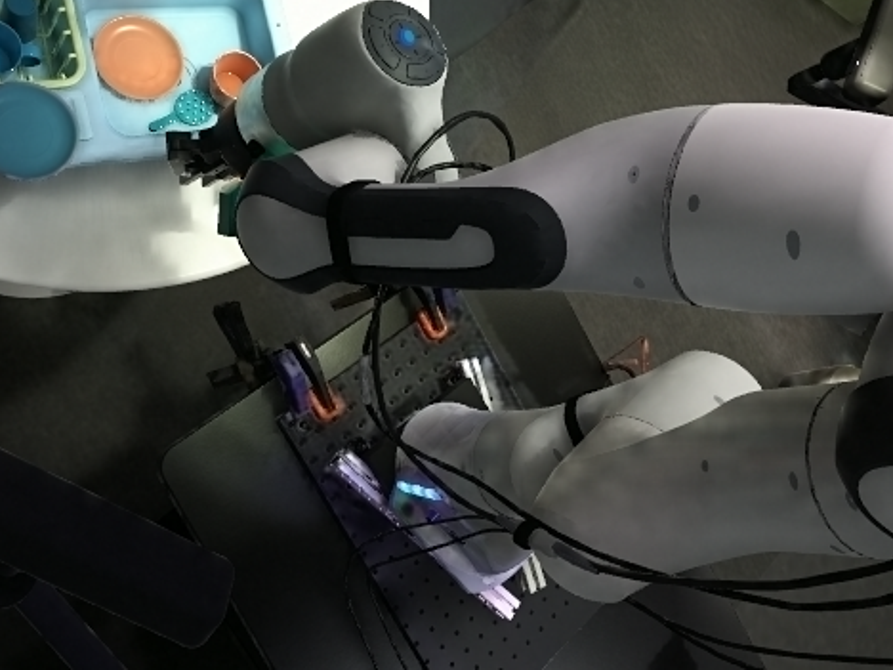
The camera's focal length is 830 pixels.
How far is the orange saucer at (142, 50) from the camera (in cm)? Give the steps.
True span ≈ 9.7 cm
Edges: (138, 15), (138, 99)
Span in the image = 99 − 15 = 84 px
Depth = focal length × true span ÷ span in the image = 830 × 9.7 ÷ 84 = 95.8 cm
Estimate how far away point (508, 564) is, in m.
0.926
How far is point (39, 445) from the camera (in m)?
1.850
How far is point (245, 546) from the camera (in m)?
0.938
